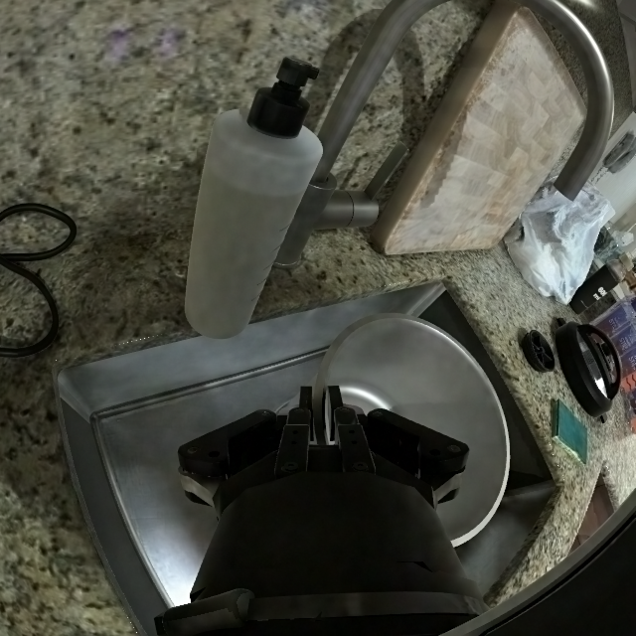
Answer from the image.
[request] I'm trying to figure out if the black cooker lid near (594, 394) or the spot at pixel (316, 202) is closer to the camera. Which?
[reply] spot at pixel (316, 202)
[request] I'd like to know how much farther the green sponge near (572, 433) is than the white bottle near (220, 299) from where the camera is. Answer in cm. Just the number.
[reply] 16.5
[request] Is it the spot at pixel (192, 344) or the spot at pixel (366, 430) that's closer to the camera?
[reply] spot at pixel (366, 430)
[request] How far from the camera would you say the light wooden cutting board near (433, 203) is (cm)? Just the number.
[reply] 37.3
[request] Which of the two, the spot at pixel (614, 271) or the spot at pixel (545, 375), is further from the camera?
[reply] spot at pixel (614, 271)
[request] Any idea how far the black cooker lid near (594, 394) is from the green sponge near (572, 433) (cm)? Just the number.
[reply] 12.9
